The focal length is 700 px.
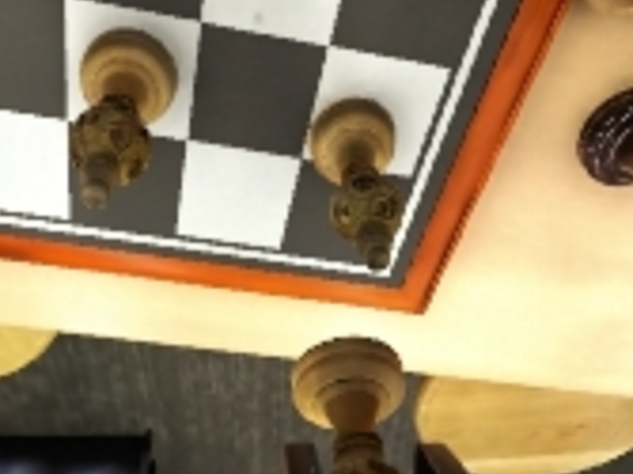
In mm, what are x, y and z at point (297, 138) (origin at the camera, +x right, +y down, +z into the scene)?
(-8, -31, 244)

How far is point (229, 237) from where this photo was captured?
0.873 feet

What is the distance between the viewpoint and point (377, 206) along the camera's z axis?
20.4 centimetres

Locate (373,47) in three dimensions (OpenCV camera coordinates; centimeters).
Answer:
(1.6, -5.6, 22.8)

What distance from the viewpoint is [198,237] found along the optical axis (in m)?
0.265

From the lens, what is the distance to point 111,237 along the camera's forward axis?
262mm

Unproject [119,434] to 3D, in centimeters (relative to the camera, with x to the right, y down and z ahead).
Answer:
(-56.2, 56.4, 188.8)

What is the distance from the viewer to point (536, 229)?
0.987 feet

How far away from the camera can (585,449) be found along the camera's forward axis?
92.7 cm

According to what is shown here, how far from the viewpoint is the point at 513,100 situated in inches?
9.68

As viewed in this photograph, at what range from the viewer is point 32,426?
6.053 feet

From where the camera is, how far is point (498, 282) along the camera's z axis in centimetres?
31.7

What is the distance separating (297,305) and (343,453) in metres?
0.152

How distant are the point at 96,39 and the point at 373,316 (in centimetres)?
17.1
